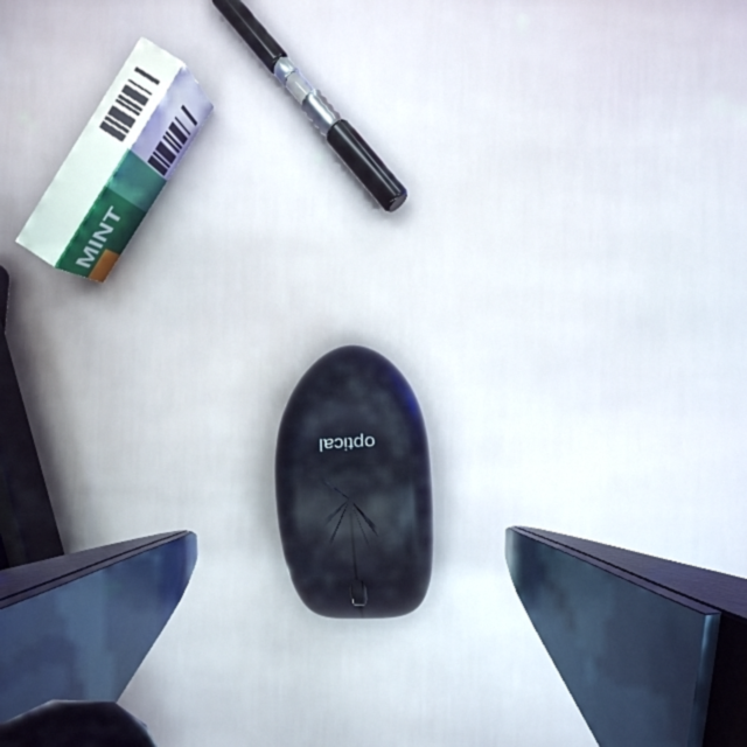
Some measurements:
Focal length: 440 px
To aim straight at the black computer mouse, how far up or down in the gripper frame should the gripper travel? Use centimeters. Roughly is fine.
up by 1 centimeter
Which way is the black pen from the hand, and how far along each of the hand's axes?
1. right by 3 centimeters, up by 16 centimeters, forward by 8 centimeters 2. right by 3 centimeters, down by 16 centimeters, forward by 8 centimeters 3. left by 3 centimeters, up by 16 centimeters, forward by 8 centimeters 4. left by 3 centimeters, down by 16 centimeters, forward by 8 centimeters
3
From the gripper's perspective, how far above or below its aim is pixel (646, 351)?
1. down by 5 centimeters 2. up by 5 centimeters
2
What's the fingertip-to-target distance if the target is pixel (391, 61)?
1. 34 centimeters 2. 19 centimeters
2
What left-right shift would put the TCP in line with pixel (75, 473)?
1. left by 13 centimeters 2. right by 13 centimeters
1
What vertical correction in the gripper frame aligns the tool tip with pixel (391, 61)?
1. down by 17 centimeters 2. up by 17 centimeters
2
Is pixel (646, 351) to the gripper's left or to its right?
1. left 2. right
2
